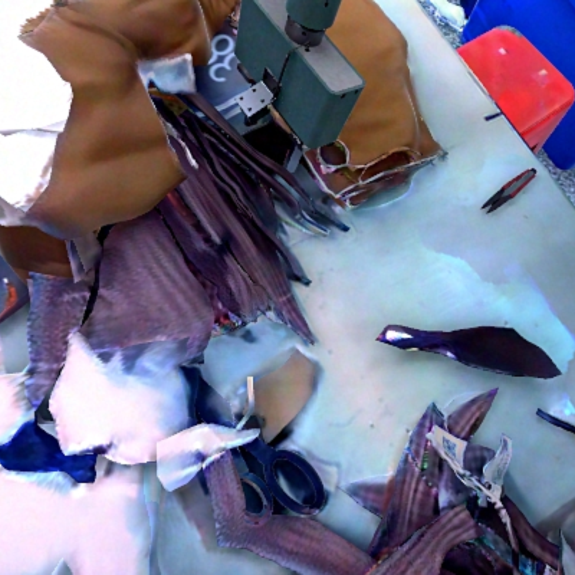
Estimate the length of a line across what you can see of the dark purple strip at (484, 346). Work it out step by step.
Actual size: about 19.1 cm
Edges: (384, 328), (550, 359)
Size in the image = sqrt((550 - 384)^2 + (359 - 328)^2) = 169 px
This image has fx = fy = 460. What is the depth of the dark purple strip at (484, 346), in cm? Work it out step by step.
Distance from the camera = focal length * actual size / size in the image = 460 * 19.1 / 169 = 52.0 cm
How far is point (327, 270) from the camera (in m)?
0.549
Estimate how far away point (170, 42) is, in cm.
44.2
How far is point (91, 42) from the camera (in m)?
0.379
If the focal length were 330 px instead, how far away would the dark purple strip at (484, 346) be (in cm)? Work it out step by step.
Distance from the camera = focal length * actual size / size in the image = 330 * 19.1 / 169 = 37.3 cm
